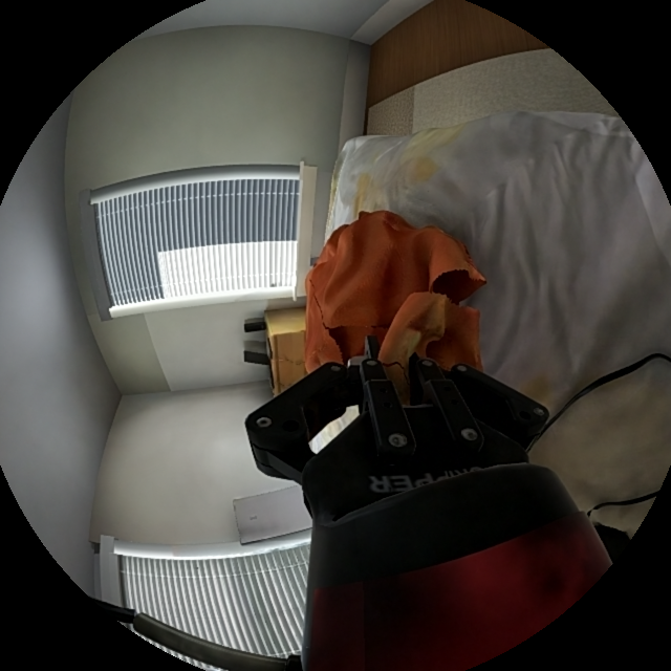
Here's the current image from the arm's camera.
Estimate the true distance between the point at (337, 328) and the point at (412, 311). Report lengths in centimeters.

Looks like 14.0 centimeters.

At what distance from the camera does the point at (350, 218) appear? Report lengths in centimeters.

The point at (350, 218) sits about 47.1 centimeters away.

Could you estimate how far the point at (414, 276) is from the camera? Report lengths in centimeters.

It's roughly 24.4 centimeters from the lens.

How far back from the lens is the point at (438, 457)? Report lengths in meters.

Depth: 0.069 meters.

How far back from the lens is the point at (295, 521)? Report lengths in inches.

It's roughly 48.4 inches from the lens.

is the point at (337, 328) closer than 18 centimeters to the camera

no

